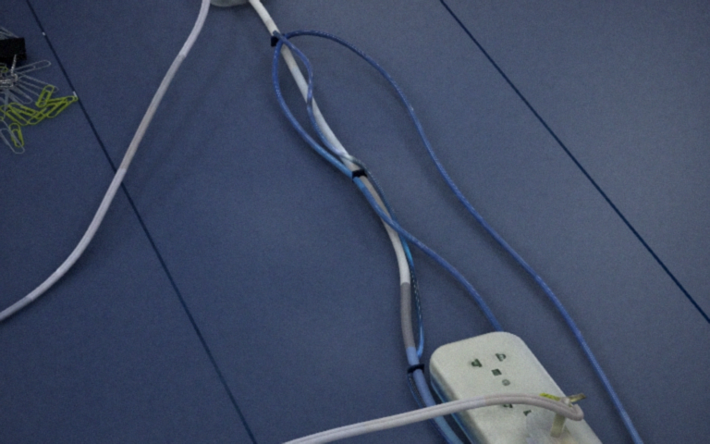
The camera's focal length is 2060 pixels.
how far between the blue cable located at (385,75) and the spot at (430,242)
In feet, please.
Around 0.6 feet
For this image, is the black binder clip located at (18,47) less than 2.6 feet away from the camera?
No
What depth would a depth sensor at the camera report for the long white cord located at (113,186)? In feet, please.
Around 4.4 feet
